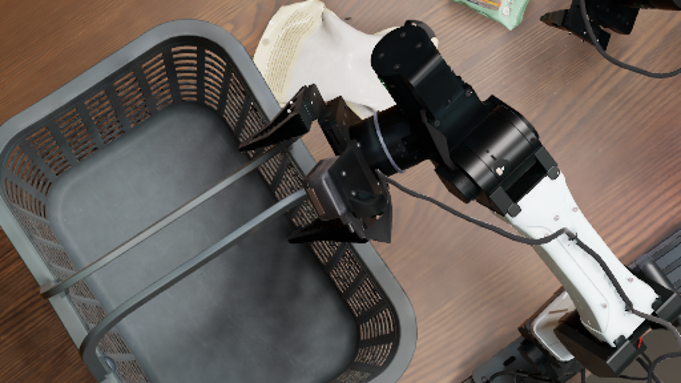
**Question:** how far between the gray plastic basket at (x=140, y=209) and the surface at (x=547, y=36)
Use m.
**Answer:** 0.51

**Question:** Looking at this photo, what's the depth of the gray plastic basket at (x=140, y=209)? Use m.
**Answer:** 2.42

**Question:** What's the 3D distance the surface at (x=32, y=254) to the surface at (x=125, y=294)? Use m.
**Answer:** 0.26

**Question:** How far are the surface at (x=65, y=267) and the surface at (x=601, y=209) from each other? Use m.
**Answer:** 0.61

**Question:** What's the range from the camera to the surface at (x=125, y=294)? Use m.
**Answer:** 2.41

